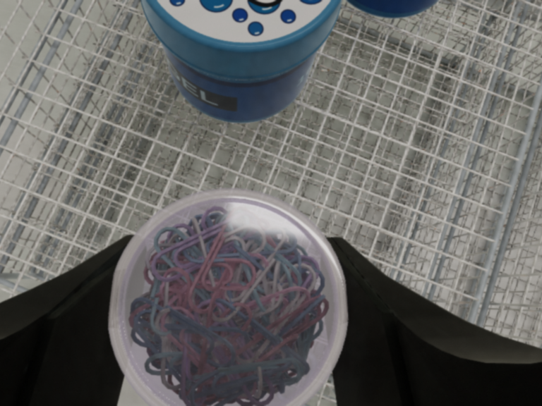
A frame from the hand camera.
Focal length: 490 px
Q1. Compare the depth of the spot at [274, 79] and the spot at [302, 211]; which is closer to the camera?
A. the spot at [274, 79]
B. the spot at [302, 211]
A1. A

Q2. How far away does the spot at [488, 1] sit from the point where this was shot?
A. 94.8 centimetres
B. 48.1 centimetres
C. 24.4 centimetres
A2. B

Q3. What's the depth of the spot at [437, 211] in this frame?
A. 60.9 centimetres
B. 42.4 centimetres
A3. B

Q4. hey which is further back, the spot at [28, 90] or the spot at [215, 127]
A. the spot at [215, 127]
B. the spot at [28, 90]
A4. A

